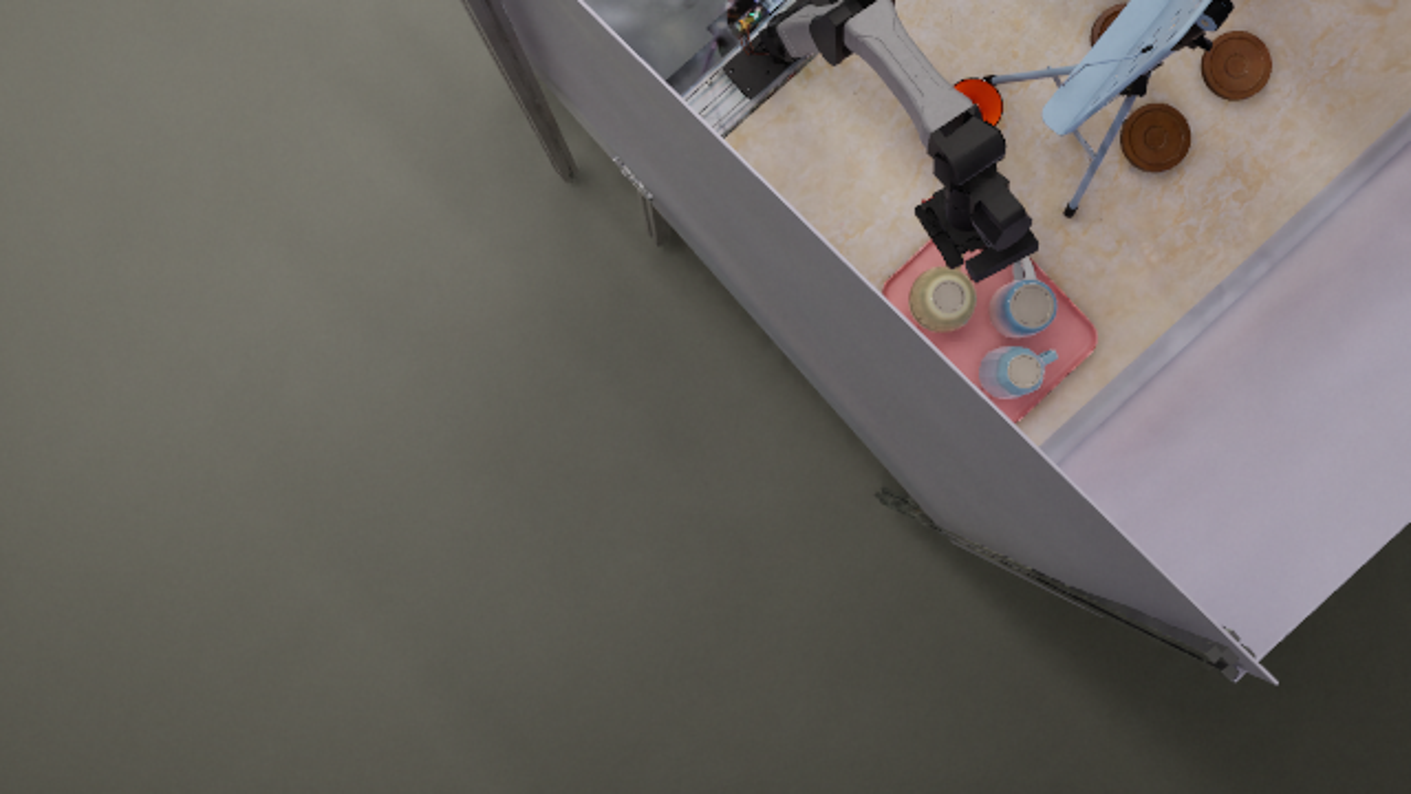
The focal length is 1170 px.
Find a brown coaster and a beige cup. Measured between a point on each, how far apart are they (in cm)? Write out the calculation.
Brown coaster: at (1242, 62), depth ~ 189.2 cm
Beige cup: at (938, 312), depth ~ 179.3 cm
Difference across the image ~ 65.3 cm
Depth difference = 189.2 - 179.3 = 9.9 cm
Total distance = sqrt(difference across the image**2 + depth difference**2) = sqrt(65.3**2 + 9.9**2) = 66.0 cm
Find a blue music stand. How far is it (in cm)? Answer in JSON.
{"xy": [1125, 51], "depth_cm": 143.1}
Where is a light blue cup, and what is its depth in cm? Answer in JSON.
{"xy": [999, 380], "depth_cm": 178.6}
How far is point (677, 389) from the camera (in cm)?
263.7
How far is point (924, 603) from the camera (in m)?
2.644
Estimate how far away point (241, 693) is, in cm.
261.4
